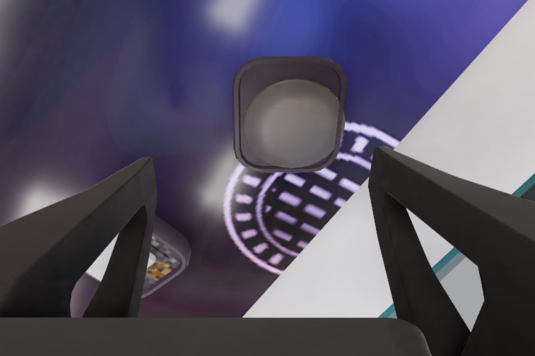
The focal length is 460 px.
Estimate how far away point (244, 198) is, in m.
0.174
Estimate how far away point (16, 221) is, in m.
0.080
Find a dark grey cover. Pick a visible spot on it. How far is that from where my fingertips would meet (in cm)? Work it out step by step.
Where the fingertips would meet: pixel (262, 170), depth ≈ 13.5 cm
Dark grey cover: pixel (280, 131), depth ≈ 15.2 cm
Ahead = object depth − fingertip depth = 15.2 − 13.5 = 1.7 cm
Right of the fingertips ≈ 0.6 cm
Down from the fingertips ≈ -1.2 cm
Distance = √(ahead² + right² + down²) = √(1.7² + 0.6² + (-1.2)²) = 2.2 cm
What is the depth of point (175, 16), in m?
0.137
